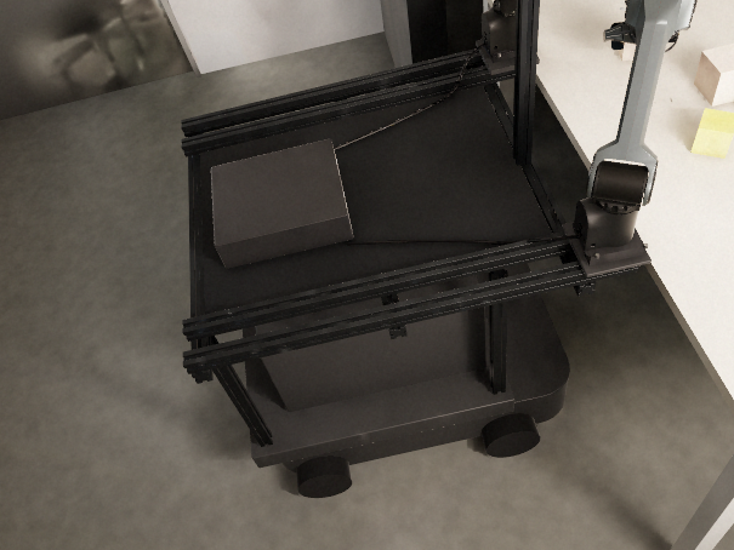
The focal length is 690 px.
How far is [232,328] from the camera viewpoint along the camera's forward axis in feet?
4.104

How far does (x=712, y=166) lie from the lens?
131.1 cm

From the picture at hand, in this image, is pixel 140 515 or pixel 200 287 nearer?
pixel 200 287

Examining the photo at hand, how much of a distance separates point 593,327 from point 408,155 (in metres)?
0.873

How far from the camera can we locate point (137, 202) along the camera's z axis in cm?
263.7

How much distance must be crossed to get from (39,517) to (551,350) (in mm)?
1468

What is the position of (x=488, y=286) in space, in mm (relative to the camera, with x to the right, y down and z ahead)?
(210, 20, 1198)

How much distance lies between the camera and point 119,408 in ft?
6.765

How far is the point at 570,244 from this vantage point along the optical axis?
4.012 feet

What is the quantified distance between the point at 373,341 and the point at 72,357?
1208 mm

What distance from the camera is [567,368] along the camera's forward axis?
1.709 meters

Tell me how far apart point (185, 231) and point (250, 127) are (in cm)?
102.0

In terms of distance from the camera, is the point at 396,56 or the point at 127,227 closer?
the point at 127,227

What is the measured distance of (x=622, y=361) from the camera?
191.5cm

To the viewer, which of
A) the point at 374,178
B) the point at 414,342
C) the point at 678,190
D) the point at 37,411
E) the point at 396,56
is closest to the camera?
the point at 678,190

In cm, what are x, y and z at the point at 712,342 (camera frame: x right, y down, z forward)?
(54.0, 10.5, 108.4)

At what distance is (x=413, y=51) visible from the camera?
2.320m
